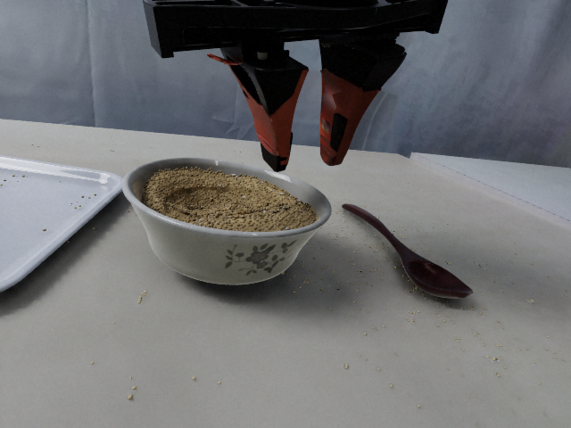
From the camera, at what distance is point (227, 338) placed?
7.03 inches

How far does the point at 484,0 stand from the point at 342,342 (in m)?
0.960

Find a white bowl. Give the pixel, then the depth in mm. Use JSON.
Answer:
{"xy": [202, 252], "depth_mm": 177}

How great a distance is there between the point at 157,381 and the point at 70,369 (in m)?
0.036

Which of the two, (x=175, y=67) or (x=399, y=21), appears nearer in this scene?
(x=399, y=21)

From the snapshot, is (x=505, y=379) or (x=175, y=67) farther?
(x=175, y=67)

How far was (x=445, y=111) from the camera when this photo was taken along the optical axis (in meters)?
0.933

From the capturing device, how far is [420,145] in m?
0.952

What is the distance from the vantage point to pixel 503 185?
646 millimetres

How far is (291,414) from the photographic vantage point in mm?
146

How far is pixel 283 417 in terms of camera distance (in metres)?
0.144

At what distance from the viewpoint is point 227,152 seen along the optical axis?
0.515 meters

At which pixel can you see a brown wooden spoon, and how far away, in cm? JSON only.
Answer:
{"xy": [425, 277], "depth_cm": 27.0}

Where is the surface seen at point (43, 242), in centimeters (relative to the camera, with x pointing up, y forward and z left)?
(-1.8, 22.0, 15.3)

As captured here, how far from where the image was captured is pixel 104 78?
1.927ft

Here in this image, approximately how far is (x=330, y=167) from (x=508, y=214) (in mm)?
264

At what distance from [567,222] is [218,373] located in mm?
569

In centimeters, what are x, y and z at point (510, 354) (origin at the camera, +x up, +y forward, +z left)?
(-8.5, 21.0, -13.6)

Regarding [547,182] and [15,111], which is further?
[547,182]
